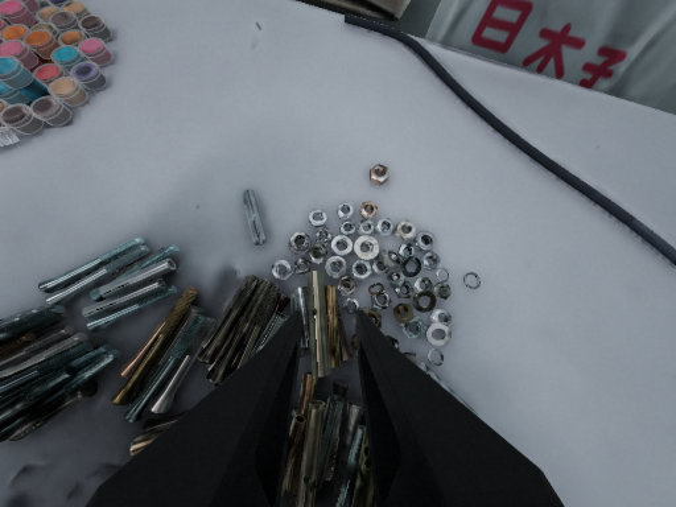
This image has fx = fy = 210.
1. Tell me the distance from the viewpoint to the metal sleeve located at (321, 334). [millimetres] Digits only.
132
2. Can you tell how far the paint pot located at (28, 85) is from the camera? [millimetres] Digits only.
184
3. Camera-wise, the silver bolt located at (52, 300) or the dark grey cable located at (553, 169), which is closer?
silver bolt
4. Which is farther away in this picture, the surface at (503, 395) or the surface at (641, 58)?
surface at (641, 58)
